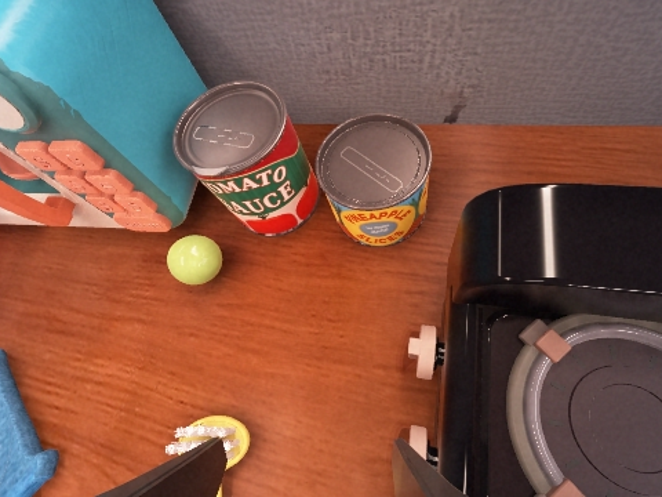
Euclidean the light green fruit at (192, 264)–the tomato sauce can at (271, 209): 2.4 in
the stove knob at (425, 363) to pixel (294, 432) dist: 3.7 in
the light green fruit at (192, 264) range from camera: 8.8 in
